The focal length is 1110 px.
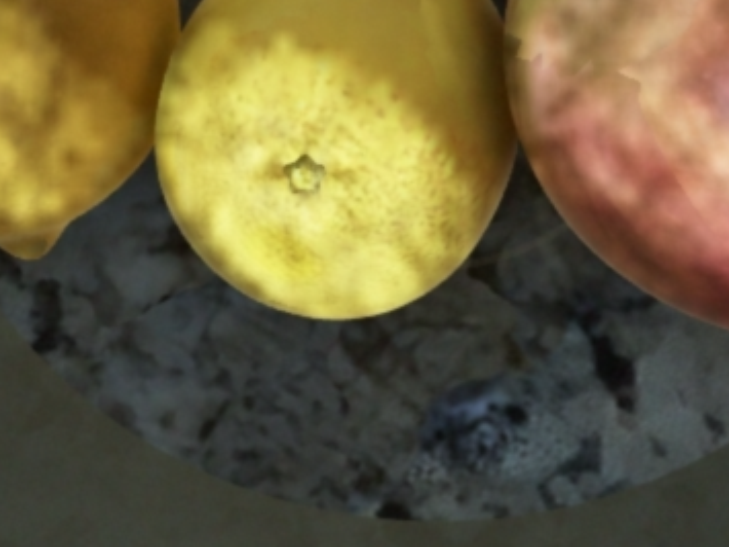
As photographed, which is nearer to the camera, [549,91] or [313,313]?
[549,91]

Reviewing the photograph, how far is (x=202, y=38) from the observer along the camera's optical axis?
0.146m

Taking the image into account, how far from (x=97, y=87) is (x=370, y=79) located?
36mm

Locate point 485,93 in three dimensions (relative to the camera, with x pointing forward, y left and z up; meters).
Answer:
(0.147, -0.016, 0.024)

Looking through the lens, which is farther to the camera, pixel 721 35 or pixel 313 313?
pixel 313 313

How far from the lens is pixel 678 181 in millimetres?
123

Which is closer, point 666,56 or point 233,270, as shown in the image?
point 666,56

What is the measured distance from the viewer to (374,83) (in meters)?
0.138

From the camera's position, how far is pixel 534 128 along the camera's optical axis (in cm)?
14.1

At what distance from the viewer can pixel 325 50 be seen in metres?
0.138

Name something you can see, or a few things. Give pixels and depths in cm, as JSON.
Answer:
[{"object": "yellow lemon", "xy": [341, 151], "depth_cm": 14.0}]

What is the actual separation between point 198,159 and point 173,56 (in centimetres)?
1.7

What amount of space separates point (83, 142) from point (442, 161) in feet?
0.157

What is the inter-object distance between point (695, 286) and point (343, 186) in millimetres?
45

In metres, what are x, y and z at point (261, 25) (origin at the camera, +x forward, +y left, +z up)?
(0.140, 0.013, 0.031)

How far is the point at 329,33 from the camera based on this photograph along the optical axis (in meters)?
0.138

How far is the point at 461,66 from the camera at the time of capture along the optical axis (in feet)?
0.473

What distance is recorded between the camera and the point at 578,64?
128 mm
